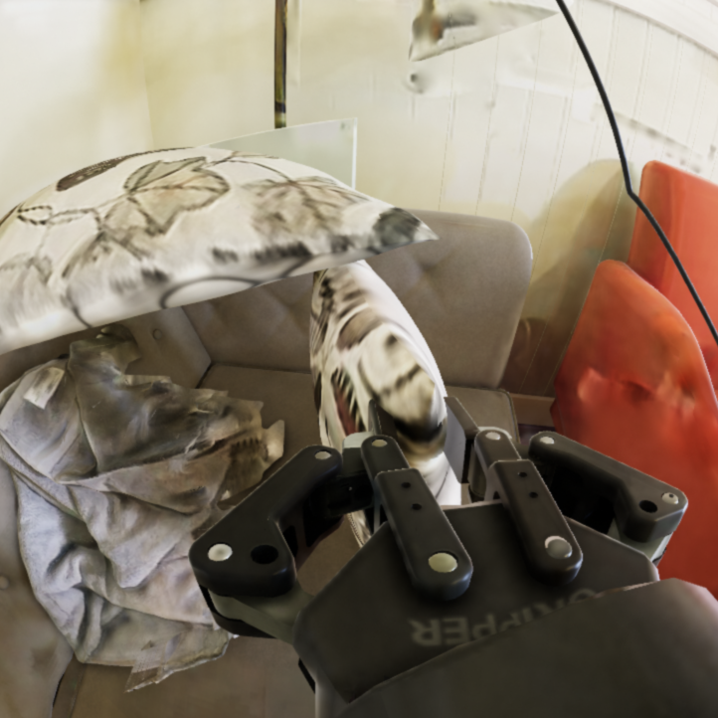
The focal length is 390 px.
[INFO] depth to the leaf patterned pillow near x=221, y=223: 9 in
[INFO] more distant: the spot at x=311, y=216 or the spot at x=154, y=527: The spot at x=154, y=527
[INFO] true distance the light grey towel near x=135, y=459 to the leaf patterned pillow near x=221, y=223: 10 in
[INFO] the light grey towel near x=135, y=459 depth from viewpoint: 13 in
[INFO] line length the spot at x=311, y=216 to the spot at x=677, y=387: 20 in
